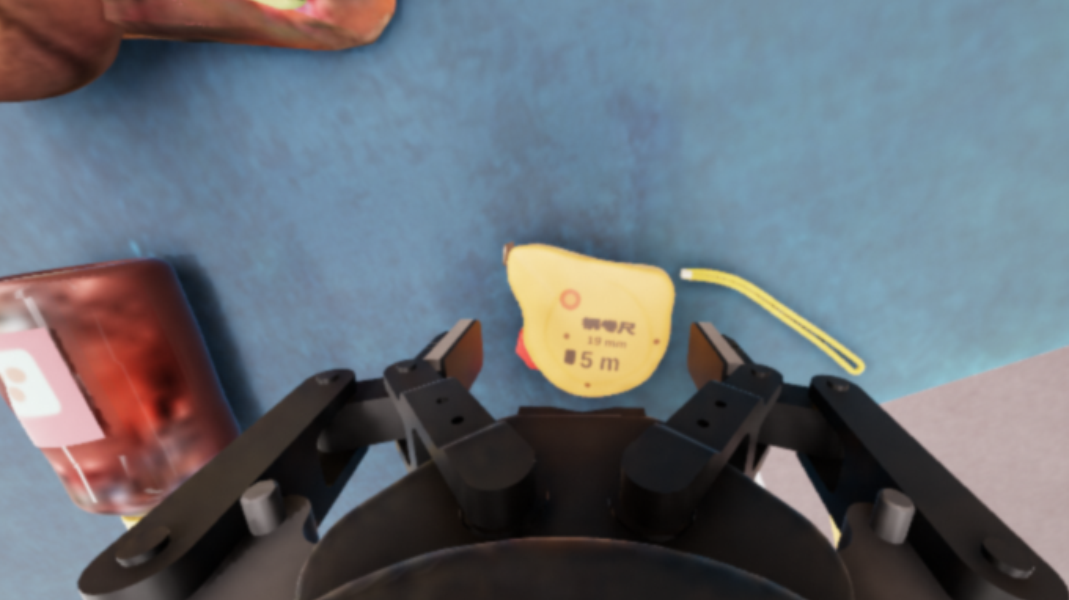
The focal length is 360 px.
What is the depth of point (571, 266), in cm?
15.5
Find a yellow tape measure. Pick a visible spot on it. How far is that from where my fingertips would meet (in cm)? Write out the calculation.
Where the fingertips would meet: pixel (585, 338), depth ≈ 15.6 cm
Yellow tape measure: pixel (577, 308), depth ≈ 15.8 cm
Forward = object depth − fingertip depth = 15.8 − 15.6 = 0.2 cm
Right of the fingertips ≈ -0.3 cm
Down from the fingertips ≈ -1.2 cm
Distance = √(forward² + right² + down²) = √(0.2² + (-0.3)² + (-1.2)²) = 1.3 cm
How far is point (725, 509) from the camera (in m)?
0.062
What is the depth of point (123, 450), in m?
0.159
